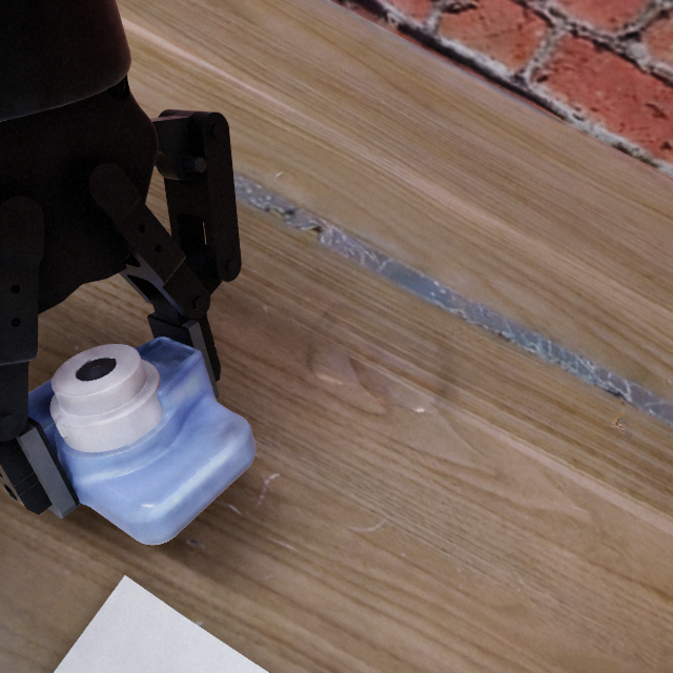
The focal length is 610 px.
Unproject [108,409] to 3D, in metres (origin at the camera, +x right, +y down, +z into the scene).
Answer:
(-0.070, 0.022, 0.186)

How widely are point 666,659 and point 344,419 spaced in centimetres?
20.5

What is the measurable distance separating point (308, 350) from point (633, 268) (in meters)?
0.279

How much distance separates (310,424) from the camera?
33.2 centimetres

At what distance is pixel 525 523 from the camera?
0.332 metres

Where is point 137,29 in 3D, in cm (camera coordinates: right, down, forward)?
(-15.6, -24.1, 47.7)

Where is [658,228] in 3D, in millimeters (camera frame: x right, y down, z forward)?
(270, -90, 508)

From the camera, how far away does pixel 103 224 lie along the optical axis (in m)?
0.180

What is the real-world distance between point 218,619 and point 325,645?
50 mm

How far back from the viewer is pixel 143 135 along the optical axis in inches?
7.23

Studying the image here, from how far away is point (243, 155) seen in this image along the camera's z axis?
0.431 meters

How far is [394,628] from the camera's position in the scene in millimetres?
286

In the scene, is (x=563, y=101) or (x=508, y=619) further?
(x=563, y=101)

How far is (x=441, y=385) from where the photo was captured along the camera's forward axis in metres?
0.367

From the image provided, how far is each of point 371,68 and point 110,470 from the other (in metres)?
0.448

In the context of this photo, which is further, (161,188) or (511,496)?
(161,188)

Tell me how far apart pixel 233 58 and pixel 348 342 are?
0.893 feet

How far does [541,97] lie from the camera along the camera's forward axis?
1.836 feet

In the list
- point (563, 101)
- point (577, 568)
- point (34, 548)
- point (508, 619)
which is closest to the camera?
point (34, 548)

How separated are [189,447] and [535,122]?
18.74 inches

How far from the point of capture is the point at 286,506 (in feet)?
0.999

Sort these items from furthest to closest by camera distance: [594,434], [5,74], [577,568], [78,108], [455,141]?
[455,141], [594,434], [577,568], [78,108], [5,74]

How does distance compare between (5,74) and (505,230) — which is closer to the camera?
(5,74)
